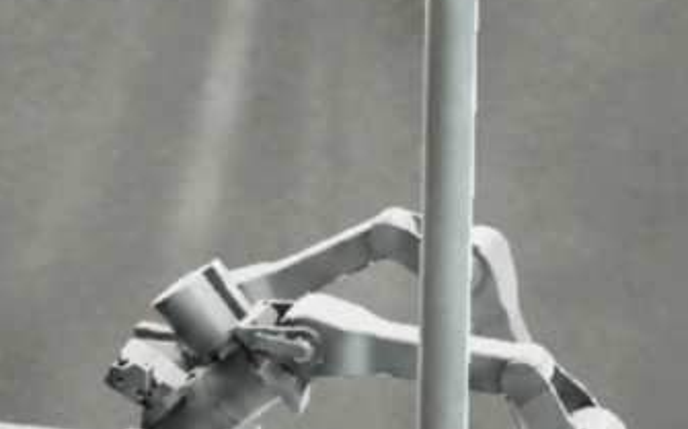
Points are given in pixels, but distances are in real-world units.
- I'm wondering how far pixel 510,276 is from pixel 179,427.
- 0.58m
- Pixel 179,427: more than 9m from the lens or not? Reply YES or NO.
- NO
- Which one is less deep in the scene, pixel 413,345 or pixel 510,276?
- Pixel 413,345
